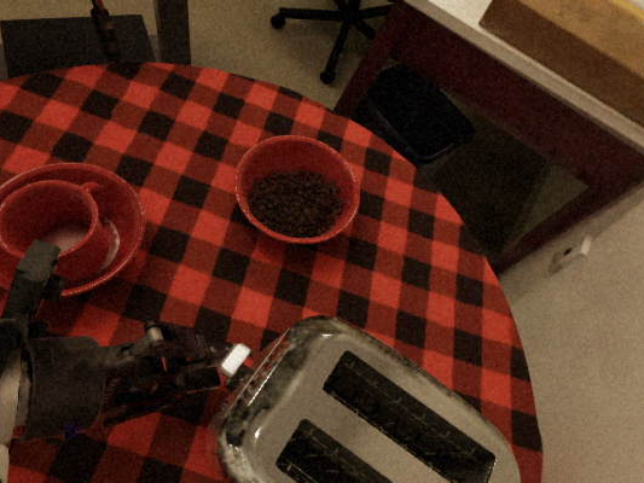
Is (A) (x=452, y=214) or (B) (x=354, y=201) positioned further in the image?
(A) (x=452, y=214)

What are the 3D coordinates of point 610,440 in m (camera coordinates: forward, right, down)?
(0.568, 0.392, 0.270)

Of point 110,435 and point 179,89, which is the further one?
point 179,89

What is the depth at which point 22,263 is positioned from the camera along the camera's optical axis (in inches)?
12.87

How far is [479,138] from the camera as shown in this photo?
1813mm

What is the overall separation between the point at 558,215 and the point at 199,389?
105.3cm

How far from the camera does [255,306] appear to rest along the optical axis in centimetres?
51.9

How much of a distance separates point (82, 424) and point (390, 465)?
22.9 cm

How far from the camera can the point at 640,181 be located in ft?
3.01

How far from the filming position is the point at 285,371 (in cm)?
31.3

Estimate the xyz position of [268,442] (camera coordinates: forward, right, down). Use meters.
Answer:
(0.287, -0.036, 0.136)

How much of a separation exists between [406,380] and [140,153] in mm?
461

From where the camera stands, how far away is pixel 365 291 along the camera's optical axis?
22.00 inches

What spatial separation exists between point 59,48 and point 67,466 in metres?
1.29

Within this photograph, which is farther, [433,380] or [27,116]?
[27,116]

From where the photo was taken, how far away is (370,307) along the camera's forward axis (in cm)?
55.0

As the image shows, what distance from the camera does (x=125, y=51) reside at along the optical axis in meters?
1.33
